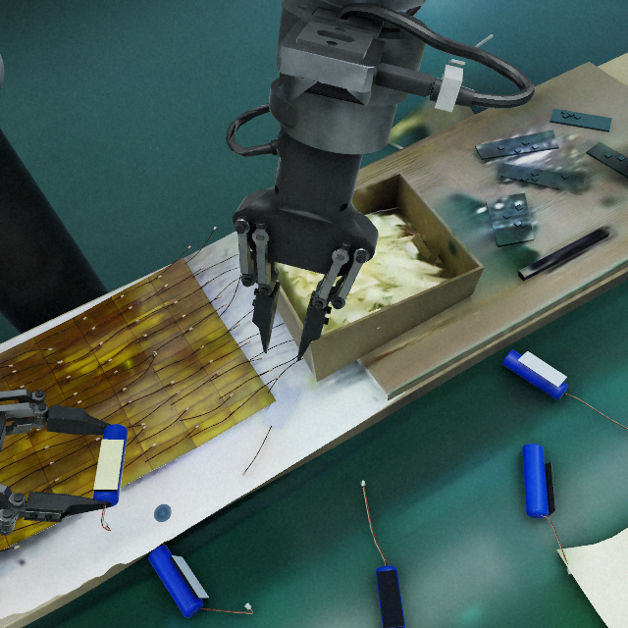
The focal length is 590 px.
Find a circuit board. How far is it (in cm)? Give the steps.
Pixel: (544, 142)
Edge pixels: (479, 154), (556, 139)
Apparent size = sqrt((556 - 479)^2 + (154 - 139)^2) = 78 px
Real size ≈ 10.5 cm
Distance = focal length * real size / apparent size = 590 * 10.5 / 78 = 79.4 cm
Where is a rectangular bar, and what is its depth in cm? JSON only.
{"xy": [542, 265], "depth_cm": 66.1}
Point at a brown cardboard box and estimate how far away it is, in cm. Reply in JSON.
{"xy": [351, 338], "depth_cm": 59.2}
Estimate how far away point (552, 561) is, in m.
0.534
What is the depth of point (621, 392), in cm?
61.6
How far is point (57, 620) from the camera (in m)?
0.544
